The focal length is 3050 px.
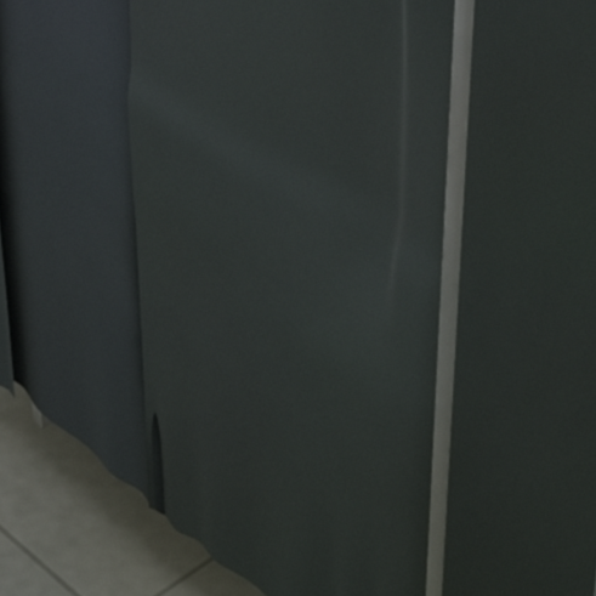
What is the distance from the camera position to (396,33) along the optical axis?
3.84 m

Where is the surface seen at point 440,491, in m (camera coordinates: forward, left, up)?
(4.115, -0.192, -0.261)

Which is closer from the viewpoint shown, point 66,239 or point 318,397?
point 318,397

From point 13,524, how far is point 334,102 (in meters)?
1.34

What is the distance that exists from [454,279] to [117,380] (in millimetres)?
1069

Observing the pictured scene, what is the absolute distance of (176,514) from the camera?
190.54 inches

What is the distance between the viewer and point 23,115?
4.59m

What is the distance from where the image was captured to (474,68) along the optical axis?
3755mm

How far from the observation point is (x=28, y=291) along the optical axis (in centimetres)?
487.3

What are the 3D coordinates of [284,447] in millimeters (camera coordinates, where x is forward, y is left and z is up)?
(4482, 20, -220)

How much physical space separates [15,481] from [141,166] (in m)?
0.95

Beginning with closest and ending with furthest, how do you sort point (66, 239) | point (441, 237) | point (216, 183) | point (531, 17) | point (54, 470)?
point (531, 17), point (441, 237), point (216, 183), point (66, 239), point (54, 470)

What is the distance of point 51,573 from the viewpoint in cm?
498.8

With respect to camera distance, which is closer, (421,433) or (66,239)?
(421,433)

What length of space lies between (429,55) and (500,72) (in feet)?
0.30

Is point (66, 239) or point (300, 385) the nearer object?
point (300, 385)

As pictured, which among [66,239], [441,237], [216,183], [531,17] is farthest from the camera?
[66,239]

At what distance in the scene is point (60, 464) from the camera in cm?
516.2

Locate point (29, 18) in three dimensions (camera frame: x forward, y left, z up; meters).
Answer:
(4.441, 0.391, 0.406)

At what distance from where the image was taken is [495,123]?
381.7cm

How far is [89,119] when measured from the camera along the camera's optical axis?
4444 mm

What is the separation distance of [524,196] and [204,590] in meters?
1.28

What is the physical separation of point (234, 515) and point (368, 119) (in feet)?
3.08
